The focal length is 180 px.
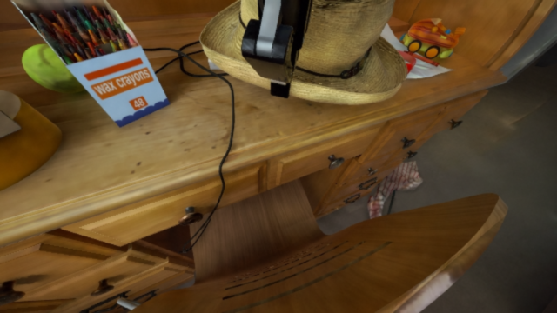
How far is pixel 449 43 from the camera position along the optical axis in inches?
16.35

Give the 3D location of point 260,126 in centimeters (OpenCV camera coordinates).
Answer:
(-2.6, -4.4, 25.8)

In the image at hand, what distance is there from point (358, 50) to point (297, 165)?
19.1 cm

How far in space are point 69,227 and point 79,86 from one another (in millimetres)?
204

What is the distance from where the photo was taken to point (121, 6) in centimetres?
41.4

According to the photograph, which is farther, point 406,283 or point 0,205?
point 0,205

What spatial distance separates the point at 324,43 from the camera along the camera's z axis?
0.205 meters

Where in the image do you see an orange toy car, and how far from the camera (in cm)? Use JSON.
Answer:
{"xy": [419, 35], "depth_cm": 43.3}

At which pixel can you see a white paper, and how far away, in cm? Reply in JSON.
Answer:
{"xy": [420, 71], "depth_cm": 39.3}

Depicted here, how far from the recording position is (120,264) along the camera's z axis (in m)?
0.331

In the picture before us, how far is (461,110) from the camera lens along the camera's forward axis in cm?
45.5

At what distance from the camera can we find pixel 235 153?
23.0 centimetres

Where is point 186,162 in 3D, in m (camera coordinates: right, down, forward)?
(-0.112, 0.007, 0.213)

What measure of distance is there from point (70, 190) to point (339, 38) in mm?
335

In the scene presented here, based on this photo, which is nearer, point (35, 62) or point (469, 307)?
point (35, 62)

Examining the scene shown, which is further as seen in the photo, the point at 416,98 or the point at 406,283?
the point at 416,98

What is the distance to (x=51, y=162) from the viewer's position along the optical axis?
201 millimetres

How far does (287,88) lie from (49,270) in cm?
40.1

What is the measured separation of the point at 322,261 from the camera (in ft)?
0.738
